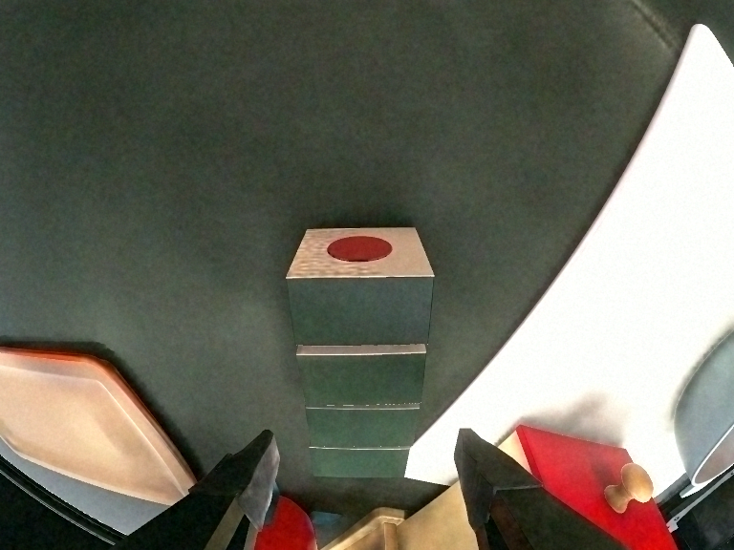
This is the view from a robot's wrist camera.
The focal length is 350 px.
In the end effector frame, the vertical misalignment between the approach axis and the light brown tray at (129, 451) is 100 mm down.
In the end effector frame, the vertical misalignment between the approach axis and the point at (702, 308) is 10 mm up.
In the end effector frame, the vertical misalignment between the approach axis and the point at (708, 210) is 64 mm up.
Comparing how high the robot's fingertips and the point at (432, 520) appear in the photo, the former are higher.
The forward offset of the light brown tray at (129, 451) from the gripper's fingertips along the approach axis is 40 mm.
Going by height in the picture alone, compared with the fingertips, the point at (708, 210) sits higher.
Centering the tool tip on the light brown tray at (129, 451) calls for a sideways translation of 158 mm left.
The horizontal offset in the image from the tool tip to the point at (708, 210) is 156 mm right.
